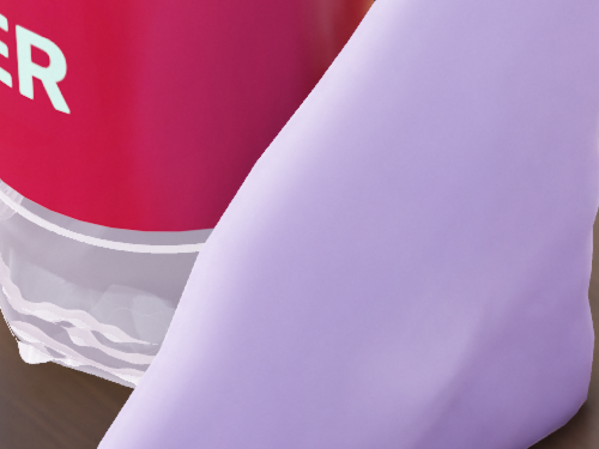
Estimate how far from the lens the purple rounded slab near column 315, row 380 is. Approx. 51.5 cm
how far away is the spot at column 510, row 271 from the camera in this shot Approx. 53.6 cm
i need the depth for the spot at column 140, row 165 Approx. 54.5 cm
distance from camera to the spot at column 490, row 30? Approx. 50.5 cm
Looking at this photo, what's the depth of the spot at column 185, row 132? Approx. 54.1 cm
